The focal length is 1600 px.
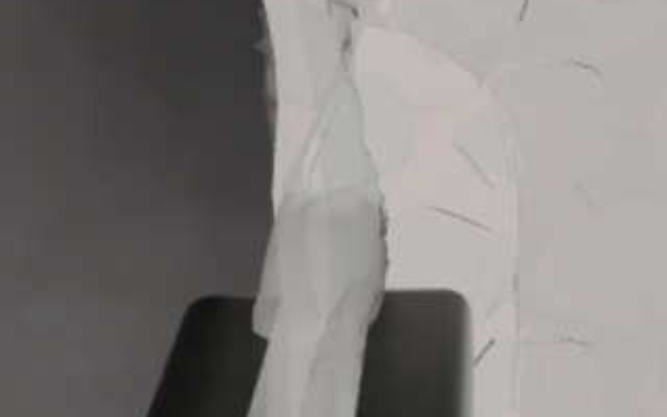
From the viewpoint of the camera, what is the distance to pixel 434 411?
0.097m

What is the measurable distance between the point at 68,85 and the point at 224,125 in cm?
1.5

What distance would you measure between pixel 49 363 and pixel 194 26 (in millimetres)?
38

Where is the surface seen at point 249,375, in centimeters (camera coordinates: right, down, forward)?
(-0.5, 1.1, 10.4)

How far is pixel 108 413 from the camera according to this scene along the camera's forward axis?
0.535 feet

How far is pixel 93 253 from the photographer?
156 mm

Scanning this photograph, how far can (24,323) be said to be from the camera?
0.160 m

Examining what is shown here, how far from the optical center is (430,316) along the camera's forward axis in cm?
11.0

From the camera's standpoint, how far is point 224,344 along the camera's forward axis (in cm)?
10.8

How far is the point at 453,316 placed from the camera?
0.361ft

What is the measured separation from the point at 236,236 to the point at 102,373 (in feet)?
0.067

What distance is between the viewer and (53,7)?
0.147 m

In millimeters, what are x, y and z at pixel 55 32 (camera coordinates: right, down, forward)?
(-25, -16, 148)

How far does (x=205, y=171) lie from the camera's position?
0.152 m

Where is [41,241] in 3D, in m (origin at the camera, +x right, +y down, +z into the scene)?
(-0.028, 0.003, 0.156)
